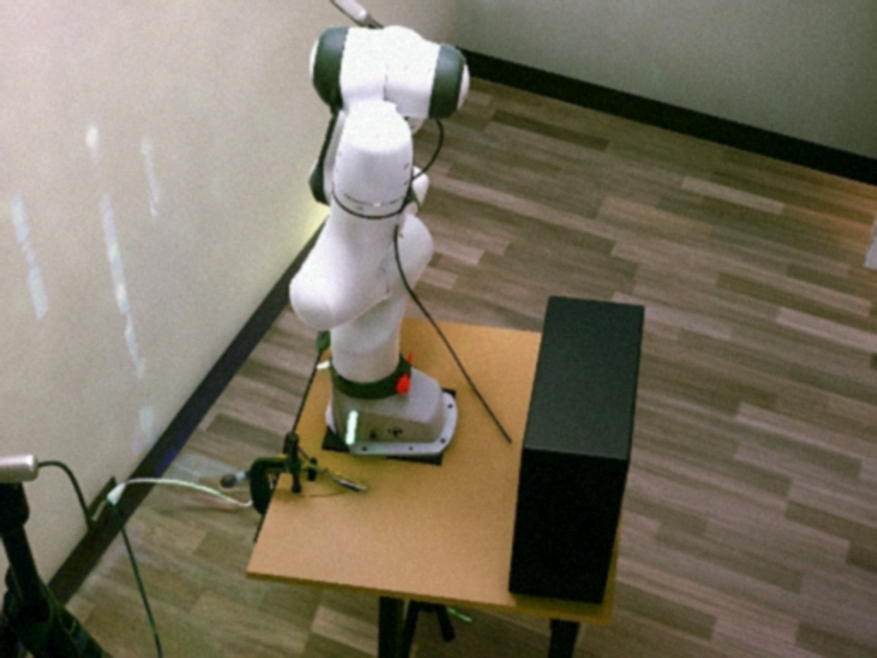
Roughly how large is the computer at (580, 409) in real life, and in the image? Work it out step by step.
Actual size ≈ 45.2 cm
Endpoints: (557, 599), (595, 299)
Apparent size = √((595 - 557)² + (599 - 299)²) = 302 px
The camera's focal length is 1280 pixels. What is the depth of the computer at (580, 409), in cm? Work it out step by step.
Depth = focal length · actual size / apparent size = 1280 · 45.2 / 302 = 191.6 cm
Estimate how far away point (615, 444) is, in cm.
170.9
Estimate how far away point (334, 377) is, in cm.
207.3
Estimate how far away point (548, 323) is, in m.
1.875
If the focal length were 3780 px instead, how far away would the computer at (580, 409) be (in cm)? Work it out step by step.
Depth = focal length · actual size / apparent size = 3780 · 45.2 / 302 = 565.7 cm
